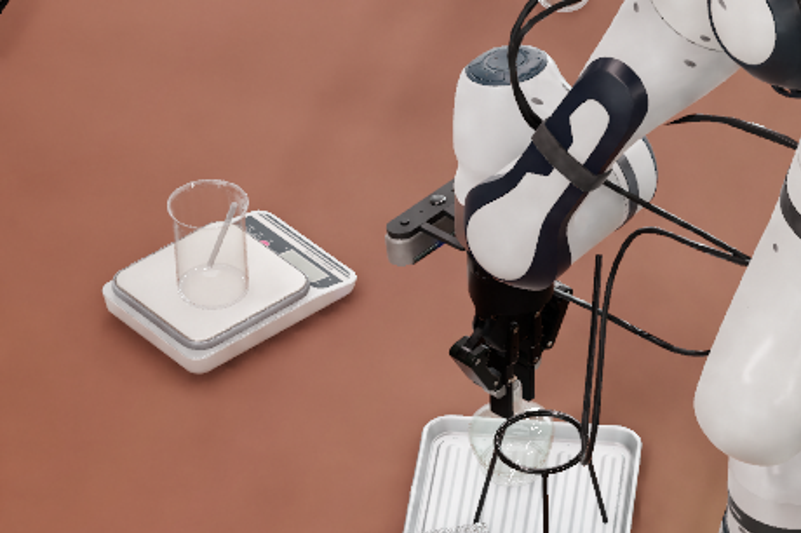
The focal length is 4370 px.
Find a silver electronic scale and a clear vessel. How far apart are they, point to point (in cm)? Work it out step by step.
Silver electronic scale: pixel (303, 274), depth ≈ 403.7 cm
Clear vessel: pixel (204, 274), depth ≈ 396.6 cm
Gap across the image ≈ 8.6 cm
Depth gap = 403.7 - 396.6 = 7.1 cm
Total distance = √(gap across the image² + depth gap²) = √(8.6² + 7.1²) = 11.2 cm
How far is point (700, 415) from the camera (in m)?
3.392
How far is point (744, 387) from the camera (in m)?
3.357
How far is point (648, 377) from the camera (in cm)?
397.9
